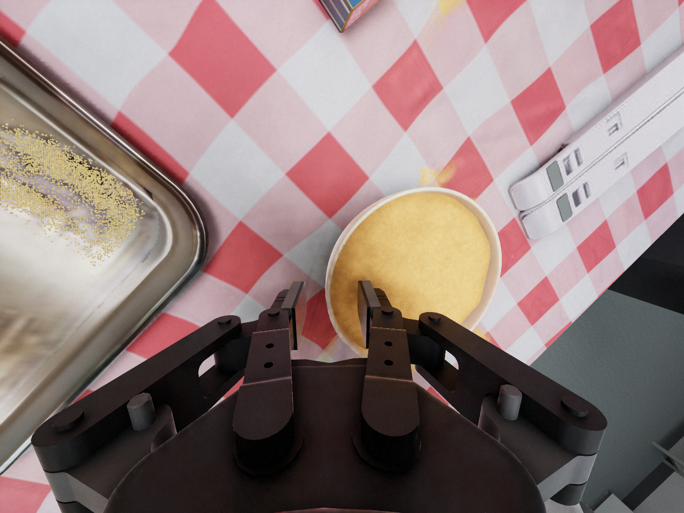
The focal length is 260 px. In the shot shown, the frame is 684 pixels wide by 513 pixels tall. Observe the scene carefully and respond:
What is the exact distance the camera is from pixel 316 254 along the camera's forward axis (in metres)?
0.20

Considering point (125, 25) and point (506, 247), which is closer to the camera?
point (125, 25)

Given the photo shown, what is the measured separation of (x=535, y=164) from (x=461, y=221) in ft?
0.39

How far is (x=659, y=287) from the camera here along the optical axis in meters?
0.43

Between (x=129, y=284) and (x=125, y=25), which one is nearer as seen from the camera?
(x=125, y=25)

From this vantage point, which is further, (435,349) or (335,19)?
(335,19)

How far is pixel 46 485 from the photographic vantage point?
19.2cm

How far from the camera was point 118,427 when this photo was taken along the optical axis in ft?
0.21

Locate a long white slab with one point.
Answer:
(582,184)

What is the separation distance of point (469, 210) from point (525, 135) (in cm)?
10.8

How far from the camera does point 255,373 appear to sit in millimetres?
68

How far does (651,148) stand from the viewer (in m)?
0.23

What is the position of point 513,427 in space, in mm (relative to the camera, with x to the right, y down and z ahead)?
(44, 44, 67)

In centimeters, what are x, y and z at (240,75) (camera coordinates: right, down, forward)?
(-5.9, -10.6, 15.2)

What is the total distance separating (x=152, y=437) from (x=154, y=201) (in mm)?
139

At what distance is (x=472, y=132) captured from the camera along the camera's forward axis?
19.9 centimetres

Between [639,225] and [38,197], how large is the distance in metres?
0.51

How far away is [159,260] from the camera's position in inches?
6.58
